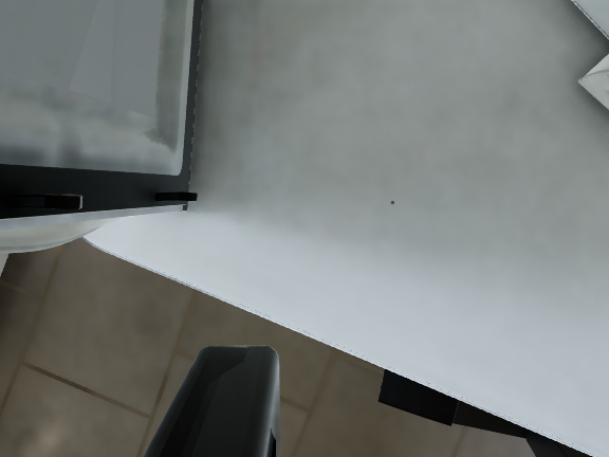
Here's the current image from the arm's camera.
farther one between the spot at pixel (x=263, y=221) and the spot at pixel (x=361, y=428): spot at pixel (x=361, y=428)
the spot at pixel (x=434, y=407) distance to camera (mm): 1007
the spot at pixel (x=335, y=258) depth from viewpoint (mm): 461
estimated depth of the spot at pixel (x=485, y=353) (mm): 450
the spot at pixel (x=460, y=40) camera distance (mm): 439
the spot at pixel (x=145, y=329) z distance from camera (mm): 1279
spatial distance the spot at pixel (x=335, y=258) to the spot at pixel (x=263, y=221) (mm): 65
